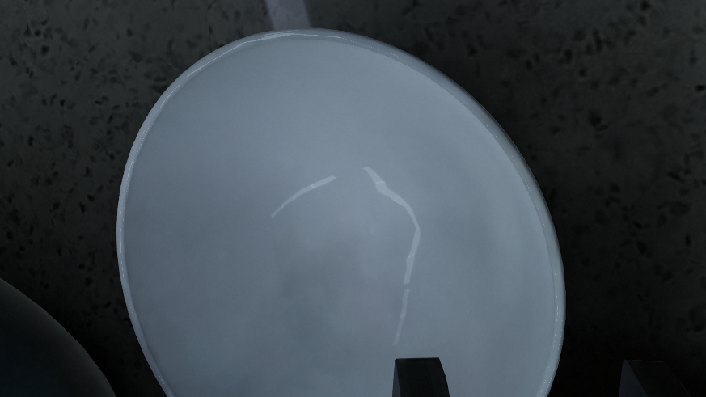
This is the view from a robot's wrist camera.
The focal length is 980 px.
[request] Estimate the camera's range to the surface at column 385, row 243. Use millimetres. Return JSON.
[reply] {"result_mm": 309}
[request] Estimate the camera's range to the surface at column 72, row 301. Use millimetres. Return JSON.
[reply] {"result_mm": 367}
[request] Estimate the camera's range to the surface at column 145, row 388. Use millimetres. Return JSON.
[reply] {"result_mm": 362}
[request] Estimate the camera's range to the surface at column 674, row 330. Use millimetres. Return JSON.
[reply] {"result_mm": 285}
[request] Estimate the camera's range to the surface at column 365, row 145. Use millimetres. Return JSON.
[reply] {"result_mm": 301}
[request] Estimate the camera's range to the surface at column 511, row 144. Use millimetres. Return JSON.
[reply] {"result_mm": 233}
